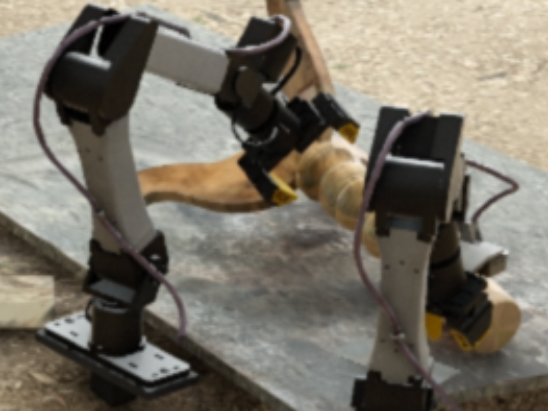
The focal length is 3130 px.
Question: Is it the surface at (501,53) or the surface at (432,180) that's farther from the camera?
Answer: The surface at (501,53)

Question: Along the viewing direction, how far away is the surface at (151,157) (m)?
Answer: 4.39 m

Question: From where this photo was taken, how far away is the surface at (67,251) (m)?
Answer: 4.06 m

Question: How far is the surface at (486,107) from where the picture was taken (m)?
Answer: 4.77 m

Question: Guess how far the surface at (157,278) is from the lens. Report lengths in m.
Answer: 3.69 m

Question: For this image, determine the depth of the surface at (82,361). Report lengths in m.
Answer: 3.77 m

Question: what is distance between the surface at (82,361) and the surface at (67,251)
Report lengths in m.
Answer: 0.32 m

